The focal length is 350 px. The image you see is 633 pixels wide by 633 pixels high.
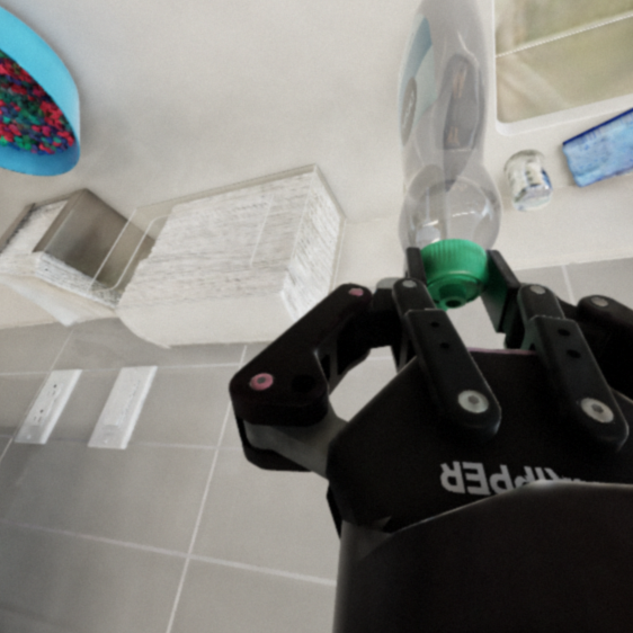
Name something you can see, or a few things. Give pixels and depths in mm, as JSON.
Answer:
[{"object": "metal napkin holder", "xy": [94, 232], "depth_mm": 532}, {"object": "clear case", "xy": [303, 196], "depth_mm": 388}, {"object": "dish soap bottle", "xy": [451, 23], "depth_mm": 167}]

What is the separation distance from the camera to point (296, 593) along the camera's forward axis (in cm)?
33.8

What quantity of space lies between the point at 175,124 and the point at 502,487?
1.509ft

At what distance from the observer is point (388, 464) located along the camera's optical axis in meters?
0.068

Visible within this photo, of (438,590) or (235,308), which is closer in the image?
(438,590)

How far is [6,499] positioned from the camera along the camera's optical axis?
1.862 ft

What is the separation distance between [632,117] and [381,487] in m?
0.418

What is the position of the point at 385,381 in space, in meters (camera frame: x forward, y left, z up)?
(0.384, -0.082, -0.069)

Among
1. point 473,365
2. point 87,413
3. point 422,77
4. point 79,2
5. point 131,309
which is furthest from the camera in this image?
point 87,413

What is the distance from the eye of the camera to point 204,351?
0.530 meters

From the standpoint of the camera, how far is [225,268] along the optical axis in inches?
15.76

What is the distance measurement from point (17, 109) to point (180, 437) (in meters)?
0.394

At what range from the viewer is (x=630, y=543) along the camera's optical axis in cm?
3.2

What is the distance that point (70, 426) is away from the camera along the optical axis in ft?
1.908

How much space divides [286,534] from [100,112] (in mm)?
490

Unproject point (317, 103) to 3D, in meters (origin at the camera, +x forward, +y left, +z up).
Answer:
(0.339, -0.004, 0.222)

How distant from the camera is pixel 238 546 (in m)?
0.382

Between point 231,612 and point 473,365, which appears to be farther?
point 231,612
